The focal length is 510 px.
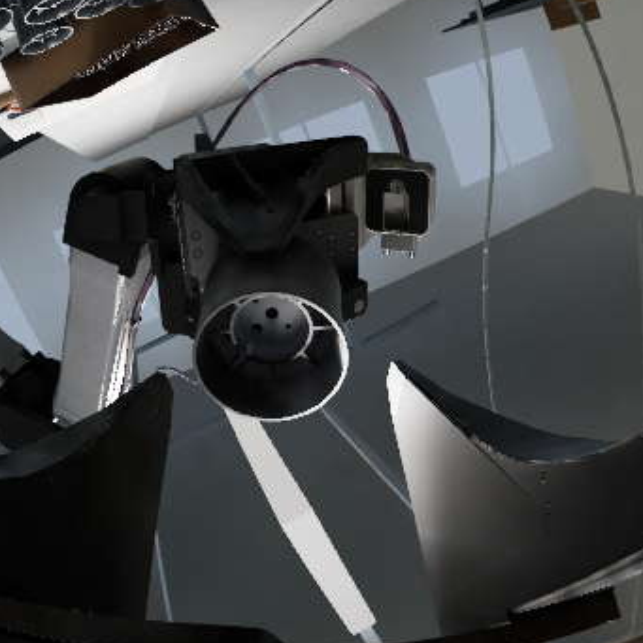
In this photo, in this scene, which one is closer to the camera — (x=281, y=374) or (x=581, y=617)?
(x=581, y=617)

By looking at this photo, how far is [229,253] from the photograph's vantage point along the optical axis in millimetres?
192

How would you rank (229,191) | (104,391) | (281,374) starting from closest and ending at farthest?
(281,374), (229,191), (104,391)

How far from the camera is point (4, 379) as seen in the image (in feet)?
1.35

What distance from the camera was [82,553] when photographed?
0.08 m

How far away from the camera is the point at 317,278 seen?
0.18 meters

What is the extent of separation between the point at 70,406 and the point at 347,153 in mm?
330

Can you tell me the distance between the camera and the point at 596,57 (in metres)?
0.26

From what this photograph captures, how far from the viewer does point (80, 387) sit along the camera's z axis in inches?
15.89

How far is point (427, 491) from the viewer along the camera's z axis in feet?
0.38

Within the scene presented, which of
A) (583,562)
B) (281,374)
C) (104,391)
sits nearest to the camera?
(583,562)

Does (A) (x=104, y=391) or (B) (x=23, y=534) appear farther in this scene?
(A) (x=104, y=391)

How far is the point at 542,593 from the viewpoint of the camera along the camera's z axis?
0.06 meters

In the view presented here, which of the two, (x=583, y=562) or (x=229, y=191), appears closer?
(x=583, y=562)

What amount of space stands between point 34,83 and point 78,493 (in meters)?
0.59

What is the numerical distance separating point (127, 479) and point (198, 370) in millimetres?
64

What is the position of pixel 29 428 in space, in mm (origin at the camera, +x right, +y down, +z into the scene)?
(-267, 107, 410)

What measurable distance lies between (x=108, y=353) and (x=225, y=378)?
24.2 centimetres

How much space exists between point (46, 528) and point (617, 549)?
0.08 m

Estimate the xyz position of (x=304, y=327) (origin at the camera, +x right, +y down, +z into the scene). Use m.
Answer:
(-0.007, 0.002, 0.201)

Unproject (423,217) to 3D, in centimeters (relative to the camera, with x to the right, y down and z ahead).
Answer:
(6.1, -6.1, 29.3)

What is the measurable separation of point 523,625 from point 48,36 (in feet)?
1.82

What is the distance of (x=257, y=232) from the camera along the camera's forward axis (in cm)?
18.0
